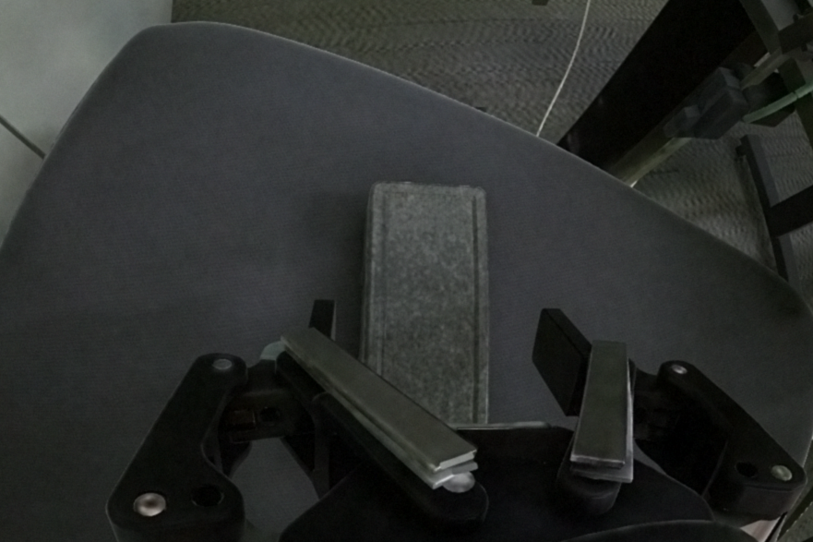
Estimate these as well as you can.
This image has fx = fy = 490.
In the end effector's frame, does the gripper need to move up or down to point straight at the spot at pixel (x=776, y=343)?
It's down in the gripper's frame.
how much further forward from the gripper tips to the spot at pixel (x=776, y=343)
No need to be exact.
0.02m.
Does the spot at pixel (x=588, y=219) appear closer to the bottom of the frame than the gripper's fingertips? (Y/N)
N.
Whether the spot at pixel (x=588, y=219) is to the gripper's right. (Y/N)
Y
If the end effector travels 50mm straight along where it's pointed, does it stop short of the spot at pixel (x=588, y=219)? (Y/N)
Y
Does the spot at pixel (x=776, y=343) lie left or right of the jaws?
Should be right.
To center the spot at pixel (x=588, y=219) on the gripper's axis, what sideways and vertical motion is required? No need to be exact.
Shift 0.09m to the right and 0.02m up.
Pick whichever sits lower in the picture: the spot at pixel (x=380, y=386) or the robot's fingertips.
In the picture, the spot at pixel (x=380, y=386) appears lower than the robot's fingertips.
